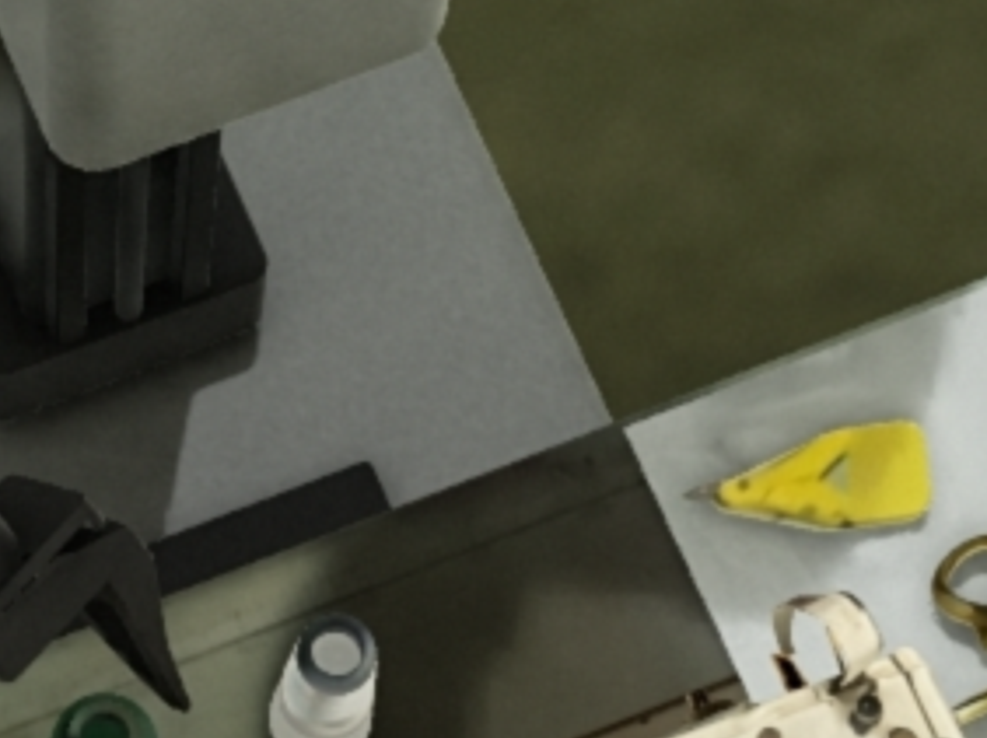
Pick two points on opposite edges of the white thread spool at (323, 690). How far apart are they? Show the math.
True size ≈ 3.8 cm
Opposite edges: (278, 685), (374, 697)
Size in the image = √((374 - 278)² + (697 - 685)²) = 97 px
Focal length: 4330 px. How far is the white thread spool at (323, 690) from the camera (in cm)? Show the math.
Distance = focal length × true size / size in the image = 4330 × 3.8 / 97 = 169.6 cm
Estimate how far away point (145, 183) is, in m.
2.054
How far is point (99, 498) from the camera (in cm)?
228.6
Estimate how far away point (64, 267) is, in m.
2.113
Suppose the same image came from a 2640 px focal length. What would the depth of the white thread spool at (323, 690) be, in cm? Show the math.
Distance = focal length × true size / size in the image = 2640 × 3.8 / 97 = 103.4 cm
